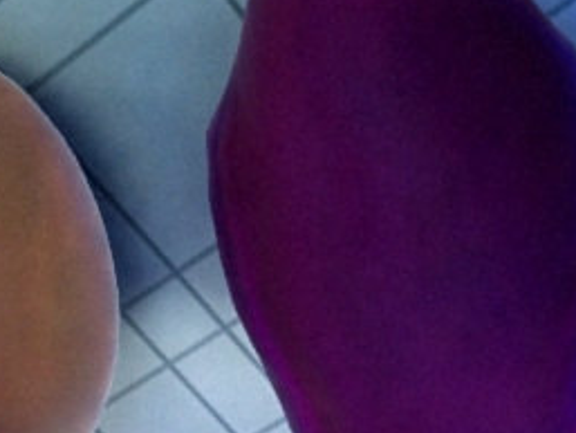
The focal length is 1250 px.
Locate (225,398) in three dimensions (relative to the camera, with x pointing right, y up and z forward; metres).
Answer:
(-0.011, -0.031, 0.213)

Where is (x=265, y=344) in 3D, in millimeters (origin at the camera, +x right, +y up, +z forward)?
(-3, -16, 159)

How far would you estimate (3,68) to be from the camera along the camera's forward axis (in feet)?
0.631

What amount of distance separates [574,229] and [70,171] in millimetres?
69

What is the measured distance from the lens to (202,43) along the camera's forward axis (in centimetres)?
18.7

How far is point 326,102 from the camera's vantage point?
0.143m

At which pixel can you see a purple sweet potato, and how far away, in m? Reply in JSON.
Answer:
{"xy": [494, 310], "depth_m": 0.144}

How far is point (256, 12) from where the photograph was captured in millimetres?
153

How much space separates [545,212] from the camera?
14.4 centimetres

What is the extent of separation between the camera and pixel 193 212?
199mm

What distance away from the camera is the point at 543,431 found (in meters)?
0.152

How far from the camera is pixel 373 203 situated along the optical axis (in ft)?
0.469
